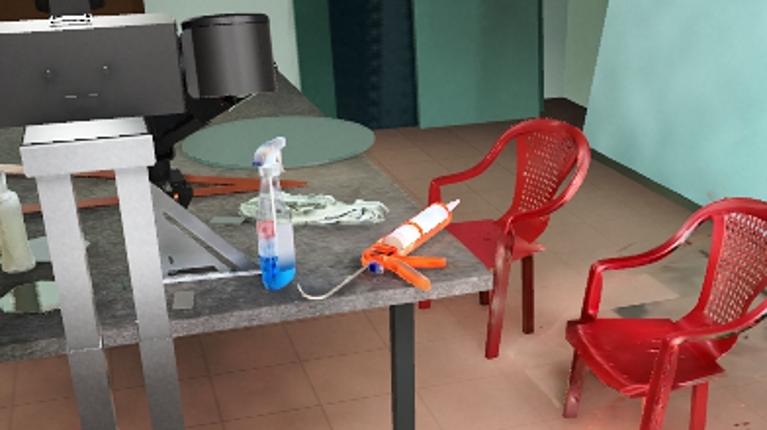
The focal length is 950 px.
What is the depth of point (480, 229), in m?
3.316
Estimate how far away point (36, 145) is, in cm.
114.2
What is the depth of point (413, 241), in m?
1.871
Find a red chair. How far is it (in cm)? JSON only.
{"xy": [509, 235], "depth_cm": 295.5}
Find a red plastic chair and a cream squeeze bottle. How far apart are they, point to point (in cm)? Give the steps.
Red plastic chair: at (613, 352), depth ≈ 246.2 cm
Cream squeeze bottle: at (16, 241), depth ≈ 182.5 cm
Gap across the image ≈ 131.7 cm
Depth gap = 246.2 − 182.5 = 63.7 cm
Straight-line distance = √(gap across the image² + depth gap²) = √(131.7² + 63.7²) = 146.3 cm
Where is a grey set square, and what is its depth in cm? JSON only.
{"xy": [194, 253], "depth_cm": 178.4}
